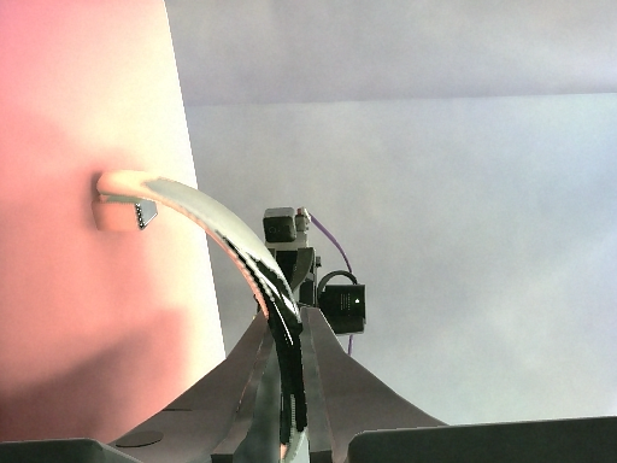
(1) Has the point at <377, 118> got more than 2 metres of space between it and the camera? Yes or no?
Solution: No
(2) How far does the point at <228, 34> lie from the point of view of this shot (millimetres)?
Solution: 772 millimetres
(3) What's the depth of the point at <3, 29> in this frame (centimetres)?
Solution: 8.9 centimetres
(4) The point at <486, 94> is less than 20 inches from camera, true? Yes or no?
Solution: No
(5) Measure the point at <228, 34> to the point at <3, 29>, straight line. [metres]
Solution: 0.729 metres
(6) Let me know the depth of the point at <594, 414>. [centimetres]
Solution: 95.4 centimetres
